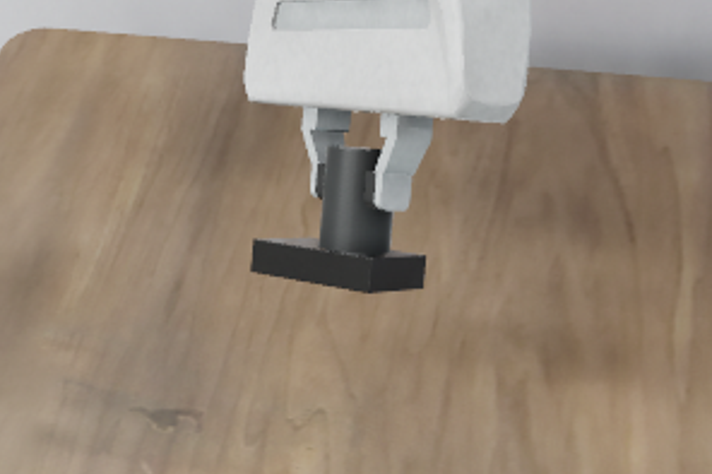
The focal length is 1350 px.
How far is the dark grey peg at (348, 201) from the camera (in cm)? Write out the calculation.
Physical size ≈ 6.9 cm
Endpoints: (334, 287), (357, 147)
Size in pixels = √((357 − 334)² + (287 − 147)²) = 142 px
Depth = focal length × physical size ÷ size in pixels = 1350 × 6.9 ÷ 142 = 65.6 cm
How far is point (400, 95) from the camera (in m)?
0.618
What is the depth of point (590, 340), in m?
0.846
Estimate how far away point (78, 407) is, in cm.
80.8
